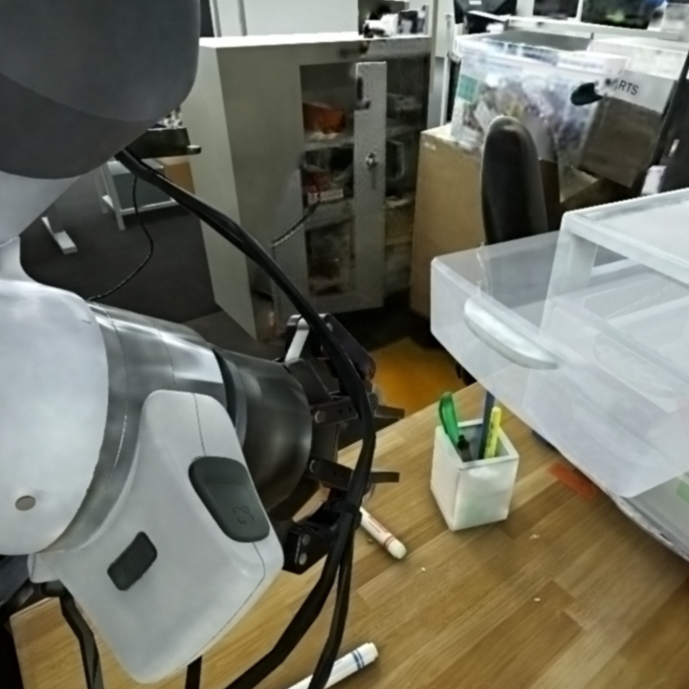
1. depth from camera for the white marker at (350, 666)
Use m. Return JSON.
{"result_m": 0.446}
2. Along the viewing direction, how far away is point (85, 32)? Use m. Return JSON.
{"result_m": 0.118}
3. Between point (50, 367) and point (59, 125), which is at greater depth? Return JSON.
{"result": "point (50, 367)"}
